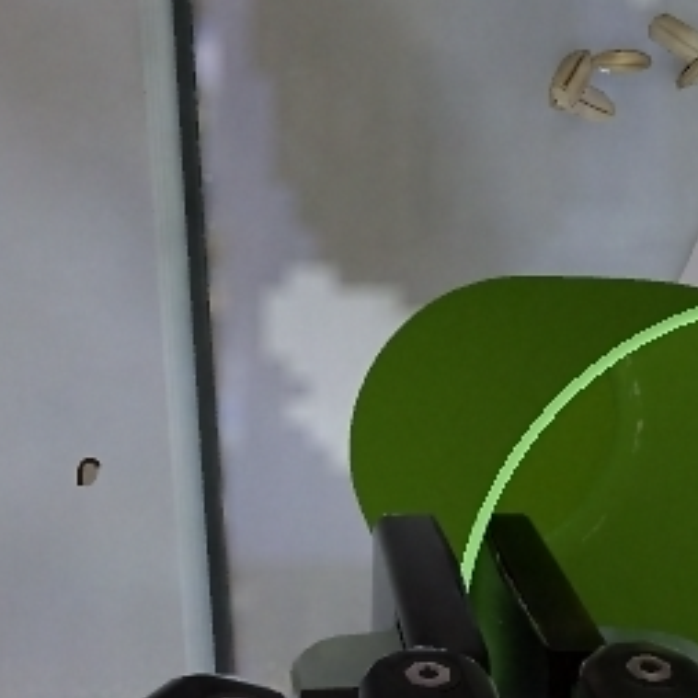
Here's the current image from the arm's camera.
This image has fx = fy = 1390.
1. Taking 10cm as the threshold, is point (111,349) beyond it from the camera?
yes
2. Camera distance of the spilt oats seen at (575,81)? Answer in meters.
0.266m
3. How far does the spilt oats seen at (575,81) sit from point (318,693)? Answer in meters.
0.165m
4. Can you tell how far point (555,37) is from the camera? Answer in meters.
0.266m
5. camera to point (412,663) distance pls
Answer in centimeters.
12.5cm
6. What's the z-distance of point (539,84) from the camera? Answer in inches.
10.5in
